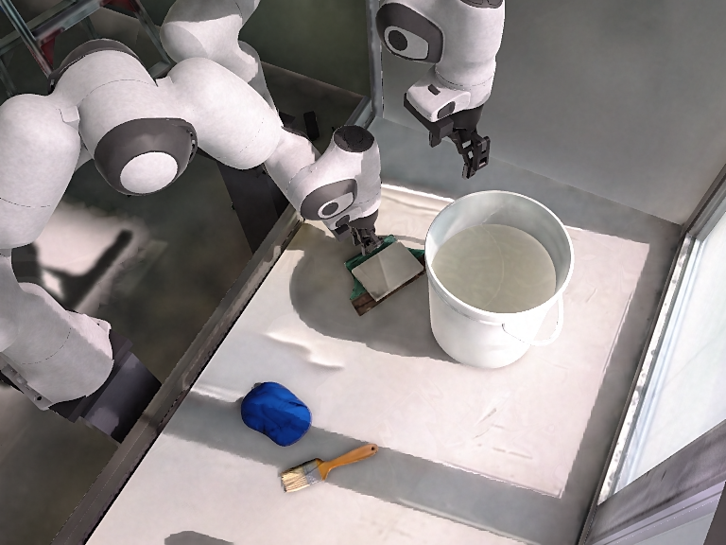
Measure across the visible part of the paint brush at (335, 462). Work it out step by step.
Real span ~ 18.6 cm
Edges: (282, 483), (378, 446)
Apparent span = sqrt((378 - 282)**2 + (483 - 446)**2) = 103 px
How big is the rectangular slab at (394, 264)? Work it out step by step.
Real span ~ 13.1 cm
Edges: (363, 286), (412, 253)
Apparent span = sqrt((412 - 363)**2 + (286 - 253)**2) = 59 px
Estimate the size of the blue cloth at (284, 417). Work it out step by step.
Real span ~ 14.3 cm
Edges: (246, 394), (307, 431)
Apparent span = sqrt((307 - 246)**2 + (431 - 394)**2) = 71 px
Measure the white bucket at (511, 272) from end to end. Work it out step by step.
Real span ~ 33.1 cm
Edges: (493, 190), (509, 363)
Apparent span = sqrt((509 - 493)**2 + (363 - 190)**2) = 174 px
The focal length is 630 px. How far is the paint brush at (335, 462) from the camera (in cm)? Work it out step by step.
Distance from the camera = focal length * real span / apparent span = 630 * 18.6 / 103 = 113.8 cm
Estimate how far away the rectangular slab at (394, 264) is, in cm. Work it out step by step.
Distance from the camera = focal length * real span / apparent span = 630 * 13.1 / 59 = 139.9 cm
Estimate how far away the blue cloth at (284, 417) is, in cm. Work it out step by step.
Distance from the camera = focal length * real span / apparent span = 630 * 14.3 / 71 = 126.9 cm
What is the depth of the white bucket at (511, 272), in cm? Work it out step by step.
Distance from the camera = focal length * real span / apparent span = 630 * 33.1 / 174 = 119.8 cm
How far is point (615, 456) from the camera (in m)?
1.09
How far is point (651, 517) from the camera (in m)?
0.75
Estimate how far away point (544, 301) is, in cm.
111.3
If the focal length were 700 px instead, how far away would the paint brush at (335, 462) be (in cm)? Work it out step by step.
Distance from the camera = focal length * real span / apparent span = 700 * 18.6 / 103 = 126.4 cm
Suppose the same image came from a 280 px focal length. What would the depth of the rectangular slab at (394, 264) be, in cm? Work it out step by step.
Distance from the camera = focal length * real span / apparent span = 280 * 13.1 / 59 = 62.2 cm
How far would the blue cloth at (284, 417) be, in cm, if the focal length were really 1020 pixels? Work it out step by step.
Distance from the camera = focal length * real span / apparent span = 1020 * 14.3 / 71 = 205.4 cm
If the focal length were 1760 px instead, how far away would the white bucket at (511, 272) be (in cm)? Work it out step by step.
Distance from the camera = focal length * real span / apparent span = 1760 * 33.1 / 174 = 334.8 cm
